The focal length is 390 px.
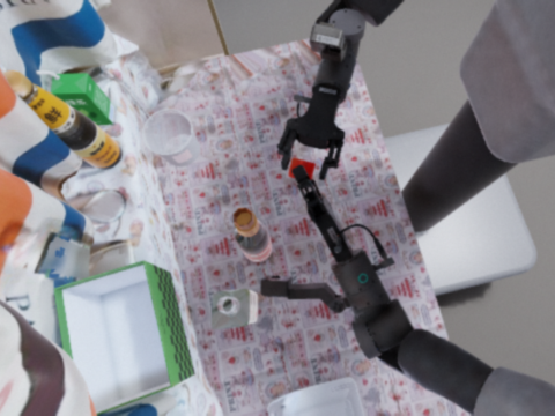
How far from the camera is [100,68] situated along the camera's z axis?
0.803m

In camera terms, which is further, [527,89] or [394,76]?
[394,76]

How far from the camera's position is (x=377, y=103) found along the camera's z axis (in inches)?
56.82

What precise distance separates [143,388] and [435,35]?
155.2 centimetres

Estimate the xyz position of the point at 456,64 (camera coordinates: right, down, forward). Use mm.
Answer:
(698, -561, 1460)

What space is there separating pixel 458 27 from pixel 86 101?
143.1 centimetres

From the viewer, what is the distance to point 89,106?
72.1cm

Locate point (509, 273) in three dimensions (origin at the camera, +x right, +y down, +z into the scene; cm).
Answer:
(62.9, 17.7, 100.3)

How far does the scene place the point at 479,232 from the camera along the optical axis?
103.7cm

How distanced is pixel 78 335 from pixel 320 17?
2.056 feet

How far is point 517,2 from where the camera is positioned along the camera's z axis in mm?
352

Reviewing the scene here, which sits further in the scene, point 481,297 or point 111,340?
point 481,297

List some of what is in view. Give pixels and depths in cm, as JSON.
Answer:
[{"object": "green checkered box", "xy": [120, 342], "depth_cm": 66.7}, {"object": "translucent plastic cup", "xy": [167, 127], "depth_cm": 89.7}, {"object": "yellow-labeled sauce bottle", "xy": [57, 113], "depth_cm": 57.9}]

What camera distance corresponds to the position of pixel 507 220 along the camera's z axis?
1039 mm

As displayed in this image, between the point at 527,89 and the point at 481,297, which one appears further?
the point at 481,297

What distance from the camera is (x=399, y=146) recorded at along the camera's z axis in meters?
1.126

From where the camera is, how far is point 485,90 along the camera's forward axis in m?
0.472

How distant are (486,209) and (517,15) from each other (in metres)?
0.804
